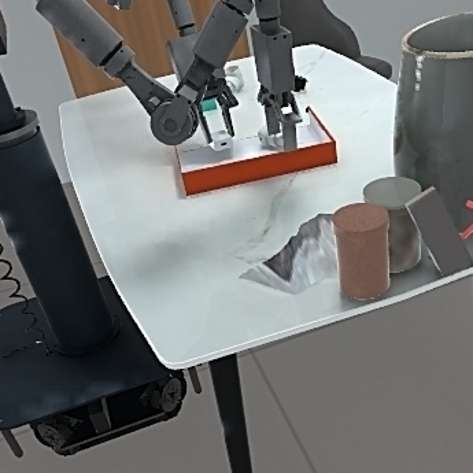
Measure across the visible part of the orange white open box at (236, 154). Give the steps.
Real size ≈ 32.2 cm
Opposite edges: (180, 169), (328, 132)
Apparent size = √((328 − 180)² + (169 − 132)²) = 153 px
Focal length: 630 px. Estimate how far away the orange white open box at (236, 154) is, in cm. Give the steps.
Distance = focal length × real size / apparent size = 630 × 32.2 / 153 = 132.6 cm
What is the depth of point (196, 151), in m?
1.41
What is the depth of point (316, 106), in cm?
154.5
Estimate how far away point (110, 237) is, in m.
1.14
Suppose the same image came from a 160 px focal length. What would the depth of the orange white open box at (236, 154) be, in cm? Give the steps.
Distance = focal length × real size / apparent size = 160 × 32.2 / 153 = 33.7 cm
